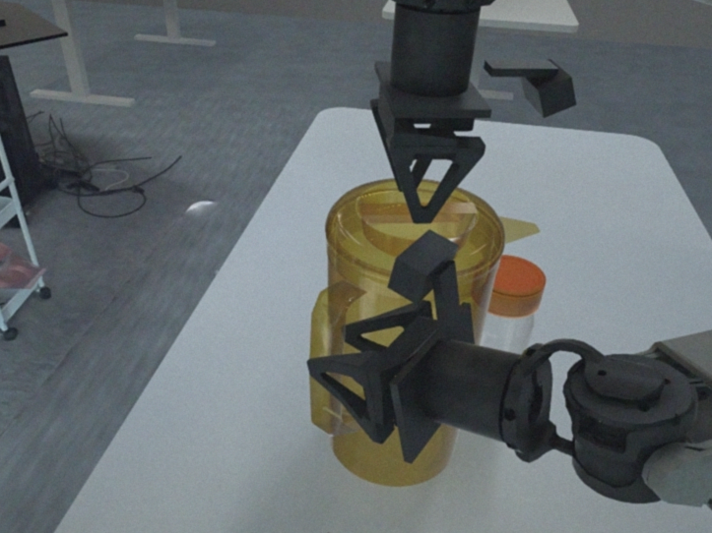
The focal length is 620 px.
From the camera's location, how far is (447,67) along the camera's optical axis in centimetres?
41.4

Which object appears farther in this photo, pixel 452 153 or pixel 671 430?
pixel 452 153

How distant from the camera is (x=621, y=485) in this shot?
0.340m

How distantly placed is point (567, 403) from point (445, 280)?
0.323ft

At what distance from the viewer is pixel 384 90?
0.442 metres

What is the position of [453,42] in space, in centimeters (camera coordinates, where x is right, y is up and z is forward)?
(6.4, 14.6, 40.5)

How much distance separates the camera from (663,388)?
335 mm

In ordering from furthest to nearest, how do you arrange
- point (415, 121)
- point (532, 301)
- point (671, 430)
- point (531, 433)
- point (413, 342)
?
point (532, 301) > point (415, 121) > point (413, 342) > point (531, 433) > point (671, 430)

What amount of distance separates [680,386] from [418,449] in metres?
0.163

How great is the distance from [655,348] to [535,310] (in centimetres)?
20.6

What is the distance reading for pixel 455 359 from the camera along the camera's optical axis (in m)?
0.397

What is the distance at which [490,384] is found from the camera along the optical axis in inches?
14.80

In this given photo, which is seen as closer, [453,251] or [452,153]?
[453,251]

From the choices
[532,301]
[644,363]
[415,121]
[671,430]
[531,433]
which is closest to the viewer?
[671,430]

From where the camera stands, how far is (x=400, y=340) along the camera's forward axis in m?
0.419

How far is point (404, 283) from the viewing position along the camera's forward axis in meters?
0.373

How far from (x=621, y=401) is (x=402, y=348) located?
0.458ft

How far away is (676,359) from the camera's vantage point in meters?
0.378

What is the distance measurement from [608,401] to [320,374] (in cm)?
20.3

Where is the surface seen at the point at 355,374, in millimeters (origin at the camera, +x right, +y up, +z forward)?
(0, -72, 409)

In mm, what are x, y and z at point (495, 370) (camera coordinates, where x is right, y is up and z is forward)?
(87, -64, 380)

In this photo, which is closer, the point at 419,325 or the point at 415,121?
the point at 419,325

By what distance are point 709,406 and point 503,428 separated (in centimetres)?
12.7
